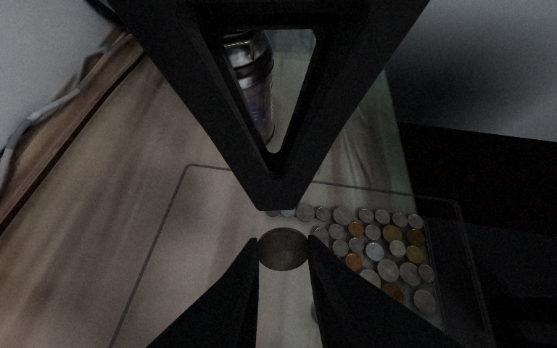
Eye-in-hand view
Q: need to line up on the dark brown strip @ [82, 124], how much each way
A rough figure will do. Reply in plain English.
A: Needs 28 cm left and 0 cm up to point at the dark brown strip @ [82, 124].
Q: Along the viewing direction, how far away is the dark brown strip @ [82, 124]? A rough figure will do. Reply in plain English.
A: It's 32 cm away.
